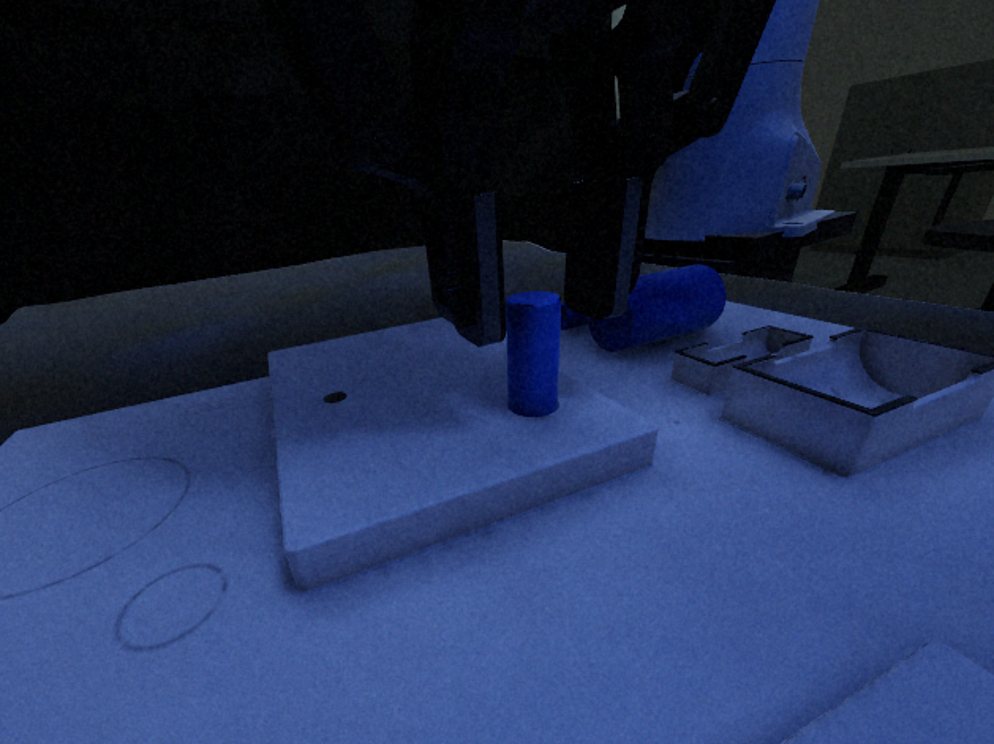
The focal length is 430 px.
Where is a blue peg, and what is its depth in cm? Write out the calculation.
Location: (527, 362)
Endpoints: (533, 292), (533, 416)
Apparent size = 416 − 292 = 124 px
Real size ≈ 3.8 cm
Distance = focal length × real size ÷ apparent size = 430 × 3.8 ÷ 124 = 13.2 cm
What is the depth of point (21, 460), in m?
0.168
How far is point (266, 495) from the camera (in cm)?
13.4
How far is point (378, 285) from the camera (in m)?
0.447
